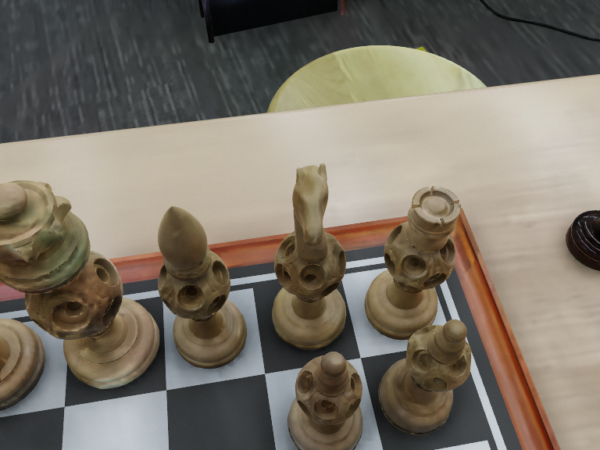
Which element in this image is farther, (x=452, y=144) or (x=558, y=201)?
(x=452, y=144)

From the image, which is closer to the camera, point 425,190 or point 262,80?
point 425,190

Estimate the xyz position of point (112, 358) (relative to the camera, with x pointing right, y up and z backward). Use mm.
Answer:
(-73, -52, -219)

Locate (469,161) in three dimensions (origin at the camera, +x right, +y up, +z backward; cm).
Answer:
(9.5, 3.6, -31.7)

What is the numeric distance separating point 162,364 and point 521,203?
0.200 m

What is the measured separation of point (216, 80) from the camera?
71.30 inches

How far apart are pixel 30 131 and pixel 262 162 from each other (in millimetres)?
1598

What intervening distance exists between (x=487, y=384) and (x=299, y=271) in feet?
0.312

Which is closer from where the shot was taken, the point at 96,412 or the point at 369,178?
the point at 96,412

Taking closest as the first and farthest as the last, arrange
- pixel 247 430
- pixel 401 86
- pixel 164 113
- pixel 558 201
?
pixel 247 430 → pixel 558 201 → pixel 401 86 → pixel 164 113

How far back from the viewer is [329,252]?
0.193 m

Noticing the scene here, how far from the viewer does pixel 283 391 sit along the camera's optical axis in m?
0.224

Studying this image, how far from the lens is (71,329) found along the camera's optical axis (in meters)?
0.183

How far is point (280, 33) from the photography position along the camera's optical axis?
193.3cm

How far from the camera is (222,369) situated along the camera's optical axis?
229 mm

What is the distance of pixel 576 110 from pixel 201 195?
9.00 inches

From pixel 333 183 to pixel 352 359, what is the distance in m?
0.109

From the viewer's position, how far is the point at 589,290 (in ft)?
0.890

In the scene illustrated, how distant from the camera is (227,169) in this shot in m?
0.315

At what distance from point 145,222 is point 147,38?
1.797 metres

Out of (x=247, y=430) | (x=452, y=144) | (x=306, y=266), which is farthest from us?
(x=452, y=144)

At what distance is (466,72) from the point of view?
0.820 metres

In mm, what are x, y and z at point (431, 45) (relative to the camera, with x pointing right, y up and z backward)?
(443, 603, -1902)
